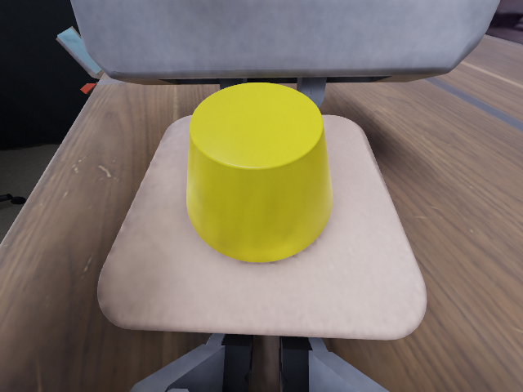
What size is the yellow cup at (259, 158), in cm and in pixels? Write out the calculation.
Actual span ~ 4.9 cm
Opposite edges: (259, 82), (259, 262)
Span in pixels = 262 - 82 = 180 px
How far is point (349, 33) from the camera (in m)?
0.082
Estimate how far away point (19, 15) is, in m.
0.944
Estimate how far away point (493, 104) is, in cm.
20.6
